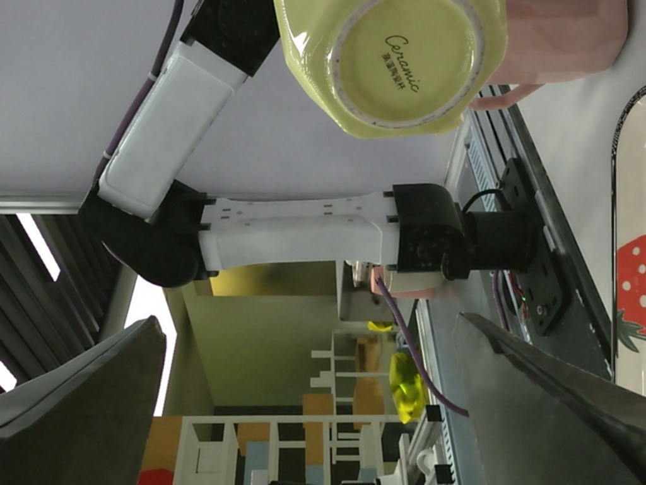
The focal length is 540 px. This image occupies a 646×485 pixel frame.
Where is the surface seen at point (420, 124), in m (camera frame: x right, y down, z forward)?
(0.032, -0.039, 0.178)

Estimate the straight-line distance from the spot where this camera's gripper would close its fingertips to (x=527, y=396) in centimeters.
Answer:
6.1

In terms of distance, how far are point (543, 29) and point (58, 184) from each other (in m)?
0.82

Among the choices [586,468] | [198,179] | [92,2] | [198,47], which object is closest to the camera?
[586,468]

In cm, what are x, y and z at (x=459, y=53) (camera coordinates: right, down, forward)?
(4.2, -5.8, 16.6)

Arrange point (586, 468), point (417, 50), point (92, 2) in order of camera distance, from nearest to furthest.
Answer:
1. point (586, 468)
2. point (417, 50)
3. point (92, 2)

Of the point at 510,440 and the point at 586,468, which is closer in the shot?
the point at 586,468

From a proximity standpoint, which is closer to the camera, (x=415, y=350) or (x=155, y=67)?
(x=155, y=67)

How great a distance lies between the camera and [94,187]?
48.0 cm

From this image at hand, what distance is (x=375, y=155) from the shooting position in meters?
0.89

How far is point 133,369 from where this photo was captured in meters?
0.12

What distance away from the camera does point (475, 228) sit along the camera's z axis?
0.55 meters

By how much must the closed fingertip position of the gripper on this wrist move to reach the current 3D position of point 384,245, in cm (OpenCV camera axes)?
(6.5, -1.4, 38.5)

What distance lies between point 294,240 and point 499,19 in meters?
0.39

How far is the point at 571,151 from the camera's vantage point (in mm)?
491

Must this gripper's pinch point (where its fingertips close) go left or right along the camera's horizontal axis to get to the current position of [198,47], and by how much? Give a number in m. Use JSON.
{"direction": "left", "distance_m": 0.087}

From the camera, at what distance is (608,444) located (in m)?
0.08

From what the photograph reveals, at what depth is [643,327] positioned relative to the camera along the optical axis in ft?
1.23

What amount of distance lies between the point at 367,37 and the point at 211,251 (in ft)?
1.30

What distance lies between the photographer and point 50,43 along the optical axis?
0.74 metres

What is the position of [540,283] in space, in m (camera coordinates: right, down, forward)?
(0.213, 0.040, 0.529)

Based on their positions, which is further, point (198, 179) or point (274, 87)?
point (198, 179)

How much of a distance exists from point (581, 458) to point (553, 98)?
1.672 feet

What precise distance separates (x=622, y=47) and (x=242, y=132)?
22.42 inches

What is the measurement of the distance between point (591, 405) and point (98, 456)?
0.09 meters

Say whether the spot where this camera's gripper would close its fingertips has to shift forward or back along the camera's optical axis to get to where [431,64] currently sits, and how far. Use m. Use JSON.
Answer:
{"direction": "forward", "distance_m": 0.025}

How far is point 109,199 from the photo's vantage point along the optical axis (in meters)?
0.49
